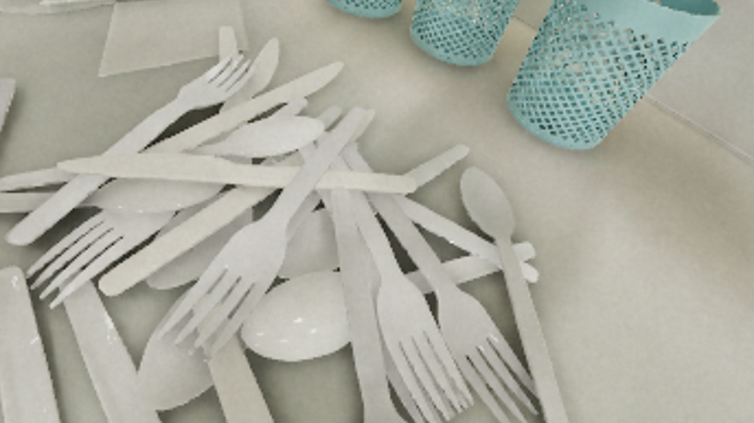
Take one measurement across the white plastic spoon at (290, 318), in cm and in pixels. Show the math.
True size ≈ 4.0 cm
Endpoints: (243, 326), (346, 310)
Apparent size = √((346 − 243)² + (326 − 310)²) = 104 px
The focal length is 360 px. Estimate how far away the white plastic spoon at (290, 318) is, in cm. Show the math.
Depth = focal length × true size ÷ apparent size = 360 × 4.0 ÷ 104 = 13.8 cm
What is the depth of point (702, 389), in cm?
17.2
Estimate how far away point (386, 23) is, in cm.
35.2
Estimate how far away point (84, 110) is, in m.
0.204
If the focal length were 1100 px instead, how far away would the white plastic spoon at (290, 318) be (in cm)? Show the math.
Depth = focal length × true size ÷ apparent size = 1100 × 4.0 ÷ 104 = 42.3 cm
